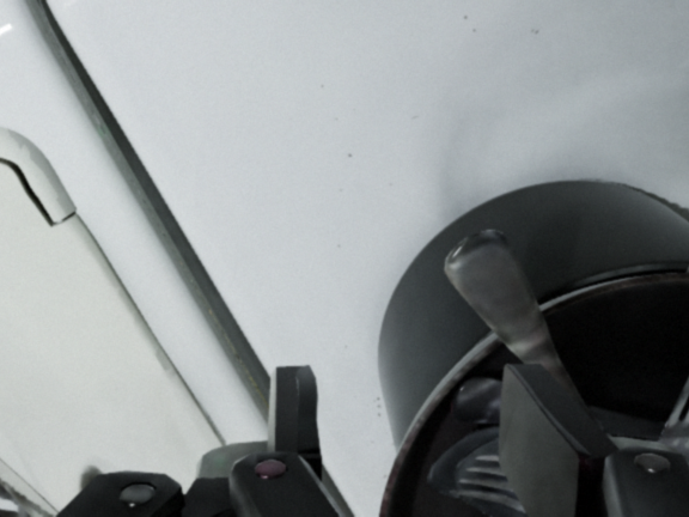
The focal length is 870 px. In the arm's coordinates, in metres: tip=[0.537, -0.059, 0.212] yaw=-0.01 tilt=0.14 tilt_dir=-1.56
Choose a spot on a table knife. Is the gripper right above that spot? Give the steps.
Table knife: at (486, 254)
Going straight down, the gripper lands at: (305, 86)
Offset right in the image ≈ 0.045 m
Offset up in the image ≈ -0.016 m
Image right, in the arm's axes = (cos(yaw), sin(yaw)) = (cos(-0.01), sin(-0.01)) = (1.000, -0.010)
Image up, in the arm's axes = (-sin(yaw), cos(yaw)) = (0.010, 1.000)
Move = offset right × image right + offset up × image up = 0.045 × (1.000, -0.010) + (-0.016) × (0.010, 1.000) = (0.045, -0.016) m
Target = tip + move = (0.537, -0.059) + (0.045, -0.016) = (0.582, -0.075) m
Length of the move = √(0.045² + (-0.016)²) = 0.048 m
Lined up (within 0.02 m)? 0.048 ≥ 0.02, so no
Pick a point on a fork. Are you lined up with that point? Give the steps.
Fork: at (687, 442)
Going straight down, the gripper lands at: (305, 86)
Offset right in the image ≈ 0.144 m
Offset up in the image ≈ -0.114 m
Image right, in the arm's axes = (cos(yaw), sin(yaw)) = (cos(-0.01), sin(-0.01)) = (1.000, -0.010)
Image up, in the arm's axes = (-sin(yaw), cos(yaw)) = (0.010, 1.000)
Move = offset right × image right + offset up × image up = 0.144 × (1.000, -0.010) + (-0.114) × (0.010, 1.000) = (0.143, -0.115) m
Target = tip + move = (0.537, -0.059) + (0.143, -0.115) = (0.680, -0.174) m
Length of the move = √(0.143² + (-0.115)²) = 0.184 m
Lined up (within 0.02 m)? 0.184 ≥ 0.02, so no
